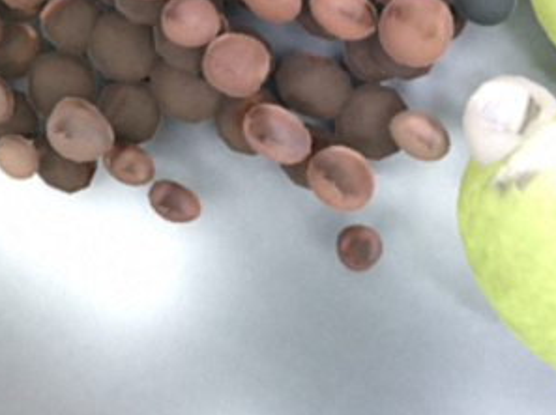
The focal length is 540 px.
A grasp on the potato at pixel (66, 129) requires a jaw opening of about 30 millimeters.
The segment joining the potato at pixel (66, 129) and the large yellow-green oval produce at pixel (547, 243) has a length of 197 millimeters.
